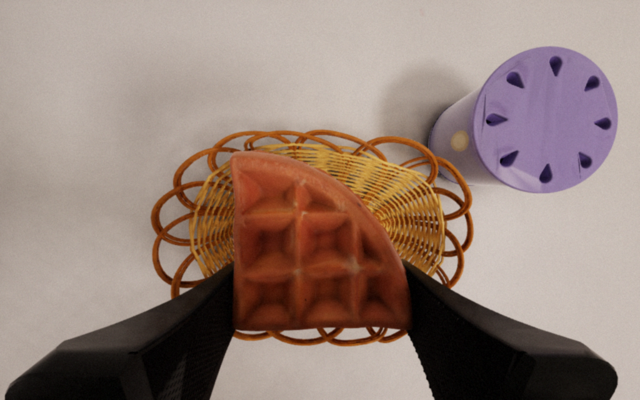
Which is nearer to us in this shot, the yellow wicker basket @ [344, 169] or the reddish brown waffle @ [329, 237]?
The reddish brown waffle.

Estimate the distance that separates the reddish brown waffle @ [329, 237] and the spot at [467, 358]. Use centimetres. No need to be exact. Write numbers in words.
Six centimetres.

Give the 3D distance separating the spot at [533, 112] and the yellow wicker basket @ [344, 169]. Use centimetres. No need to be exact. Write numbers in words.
Ten centimetres.

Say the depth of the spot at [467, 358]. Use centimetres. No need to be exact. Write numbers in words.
Six centimetres.

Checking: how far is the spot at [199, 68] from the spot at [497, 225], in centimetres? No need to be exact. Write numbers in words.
Twenty-six centimetres.

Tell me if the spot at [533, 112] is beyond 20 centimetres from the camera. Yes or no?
No.

